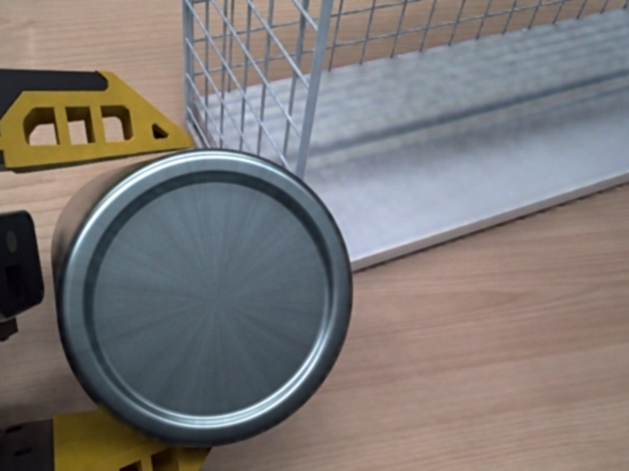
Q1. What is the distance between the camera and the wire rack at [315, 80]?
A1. 10.2 inches

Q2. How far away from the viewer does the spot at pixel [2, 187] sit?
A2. 15.8 inches

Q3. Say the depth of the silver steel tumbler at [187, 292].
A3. 7.6 inches

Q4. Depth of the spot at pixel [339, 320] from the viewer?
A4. 8.2 inches

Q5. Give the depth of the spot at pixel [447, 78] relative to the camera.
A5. 19.4 inches

